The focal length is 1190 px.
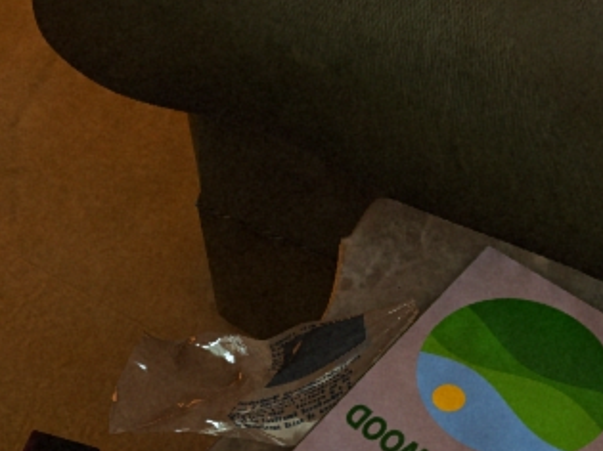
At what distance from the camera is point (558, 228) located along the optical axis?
0.768 m

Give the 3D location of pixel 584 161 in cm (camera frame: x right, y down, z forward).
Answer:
(17.8, -4.1, 74.0)

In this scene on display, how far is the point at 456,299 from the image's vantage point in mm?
775

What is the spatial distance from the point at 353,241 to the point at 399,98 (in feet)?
0.340

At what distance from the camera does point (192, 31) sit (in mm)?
823

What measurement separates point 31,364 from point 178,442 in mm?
200

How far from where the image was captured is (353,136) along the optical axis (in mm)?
811

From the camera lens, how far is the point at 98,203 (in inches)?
60.14

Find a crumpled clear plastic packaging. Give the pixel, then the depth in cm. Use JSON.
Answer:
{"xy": [178, 371], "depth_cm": 73.3}

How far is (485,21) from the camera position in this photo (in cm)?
75.6

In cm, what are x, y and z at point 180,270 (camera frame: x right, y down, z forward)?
(-14.5, 5.6, 146.7)

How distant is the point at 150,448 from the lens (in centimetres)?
132.3

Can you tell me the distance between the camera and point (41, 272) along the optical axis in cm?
146.5
